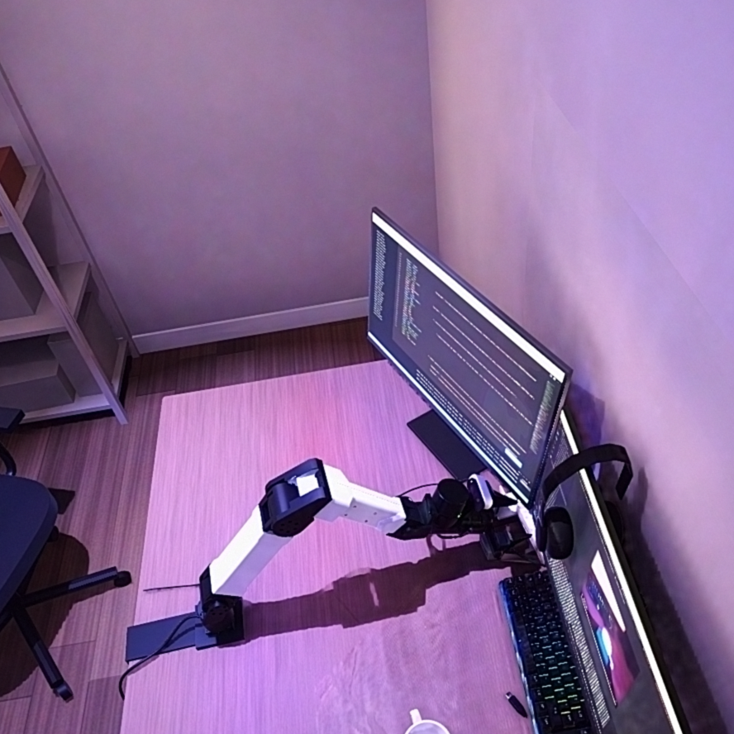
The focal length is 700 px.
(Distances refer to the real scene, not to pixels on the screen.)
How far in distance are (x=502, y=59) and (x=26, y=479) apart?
172.8 cm

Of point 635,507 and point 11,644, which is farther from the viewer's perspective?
point 11,644

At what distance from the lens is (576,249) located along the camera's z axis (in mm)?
1194

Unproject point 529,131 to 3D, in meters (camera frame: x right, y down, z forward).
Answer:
(0.316, -0.458, 1.358)

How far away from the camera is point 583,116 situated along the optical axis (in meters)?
1.064

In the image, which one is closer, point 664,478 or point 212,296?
point 664,478

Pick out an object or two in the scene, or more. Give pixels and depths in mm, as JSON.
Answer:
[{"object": "monitor", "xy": [502, 381], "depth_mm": 1285}, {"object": "headset", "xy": [550, 522], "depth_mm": 1110}]

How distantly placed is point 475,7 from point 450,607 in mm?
1336

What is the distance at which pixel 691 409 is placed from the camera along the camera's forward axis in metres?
0.861

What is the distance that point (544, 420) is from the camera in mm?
1213

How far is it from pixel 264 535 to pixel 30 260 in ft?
5.152

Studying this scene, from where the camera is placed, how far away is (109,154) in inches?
98.76

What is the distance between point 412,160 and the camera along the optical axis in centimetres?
266.3

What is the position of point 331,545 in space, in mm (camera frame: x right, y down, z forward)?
(-75, 381, 1485)

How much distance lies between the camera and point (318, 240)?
2858mm

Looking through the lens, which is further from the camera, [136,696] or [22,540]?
[22,540]

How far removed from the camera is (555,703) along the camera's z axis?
1171 mm

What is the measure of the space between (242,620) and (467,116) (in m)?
1.410
